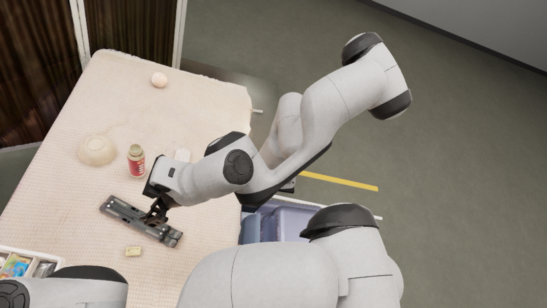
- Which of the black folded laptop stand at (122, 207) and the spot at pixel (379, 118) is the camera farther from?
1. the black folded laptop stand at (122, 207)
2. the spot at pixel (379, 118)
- 1
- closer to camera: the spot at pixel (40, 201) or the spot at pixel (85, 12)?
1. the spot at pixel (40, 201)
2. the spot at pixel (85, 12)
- 1
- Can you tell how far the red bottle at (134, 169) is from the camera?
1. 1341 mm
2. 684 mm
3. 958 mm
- 3
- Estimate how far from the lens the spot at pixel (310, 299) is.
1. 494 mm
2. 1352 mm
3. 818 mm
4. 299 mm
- 4
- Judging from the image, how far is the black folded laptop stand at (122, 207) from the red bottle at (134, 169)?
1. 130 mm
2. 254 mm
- 1
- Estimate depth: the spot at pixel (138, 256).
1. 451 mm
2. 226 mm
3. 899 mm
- 3
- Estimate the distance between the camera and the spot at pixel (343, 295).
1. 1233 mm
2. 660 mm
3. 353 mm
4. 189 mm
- 3
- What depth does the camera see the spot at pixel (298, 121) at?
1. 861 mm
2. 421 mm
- 1
